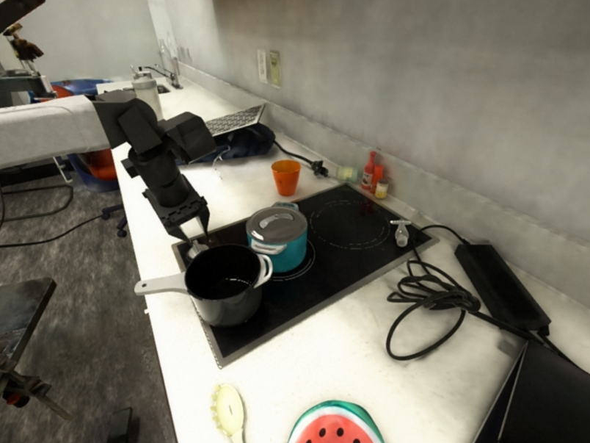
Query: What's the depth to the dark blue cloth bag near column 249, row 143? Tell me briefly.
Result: The camera is 88.0 centimeters from the dark blue cloth bag near column 249, row 143.
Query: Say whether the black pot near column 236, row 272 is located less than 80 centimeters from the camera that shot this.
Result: Yes
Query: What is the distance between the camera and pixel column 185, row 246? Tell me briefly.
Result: Its depth is about 57.7 centimeters.
